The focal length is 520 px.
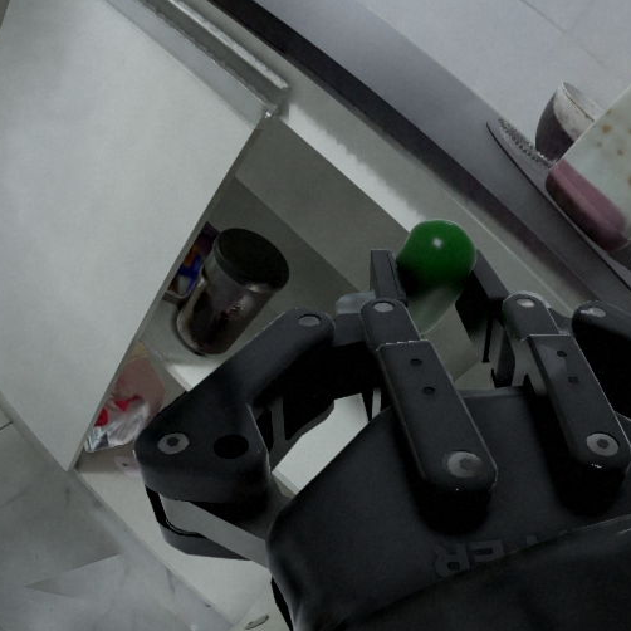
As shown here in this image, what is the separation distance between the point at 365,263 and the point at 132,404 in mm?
460

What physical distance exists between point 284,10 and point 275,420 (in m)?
0.366

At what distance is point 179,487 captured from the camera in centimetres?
8.3

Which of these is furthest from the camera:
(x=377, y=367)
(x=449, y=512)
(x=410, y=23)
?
(x=410, y=23)

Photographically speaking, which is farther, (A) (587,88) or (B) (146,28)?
(A) (587,88)

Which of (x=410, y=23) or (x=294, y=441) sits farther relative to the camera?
(x=410, y=23)

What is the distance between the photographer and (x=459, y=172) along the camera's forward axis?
1.055ft

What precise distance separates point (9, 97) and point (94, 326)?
0.941 feet

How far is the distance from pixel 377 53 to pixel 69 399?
22.46 inches

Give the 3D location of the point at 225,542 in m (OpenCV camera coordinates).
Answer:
(-0.016, 0.040, 0.086)

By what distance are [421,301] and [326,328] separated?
1.81 inches

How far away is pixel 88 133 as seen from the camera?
456 millimetres

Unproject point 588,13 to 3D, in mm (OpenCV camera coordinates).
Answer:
(404, -436, 601)

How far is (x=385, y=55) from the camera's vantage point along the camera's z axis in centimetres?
47.3

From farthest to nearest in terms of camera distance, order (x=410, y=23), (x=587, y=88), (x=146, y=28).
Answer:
(x=410, y=23), (x=587, y=88), (x=146, y=28)

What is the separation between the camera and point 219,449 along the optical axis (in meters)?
0.088

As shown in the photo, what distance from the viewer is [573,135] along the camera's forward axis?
0.514 m

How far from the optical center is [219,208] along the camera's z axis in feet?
2.830

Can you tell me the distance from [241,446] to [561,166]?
449mm

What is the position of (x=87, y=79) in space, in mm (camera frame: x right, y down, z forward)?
(-221, -222, 432)

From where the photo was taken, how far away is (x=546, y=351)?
0.327 ft

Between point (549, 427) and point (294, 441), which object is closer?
point (549, 427)

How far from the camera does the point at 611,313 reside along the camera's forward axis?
119 millimetres
